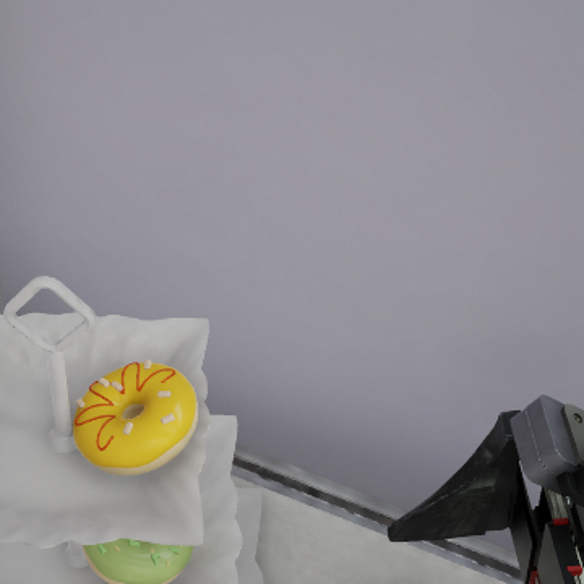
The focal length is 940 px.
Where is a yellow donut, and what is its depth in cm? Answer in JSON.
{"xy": [135, 442], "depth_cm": 47.3}
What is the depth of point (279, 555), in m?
0.740
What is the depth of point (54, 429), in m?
0.505
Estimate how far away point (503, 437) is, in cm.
54.1
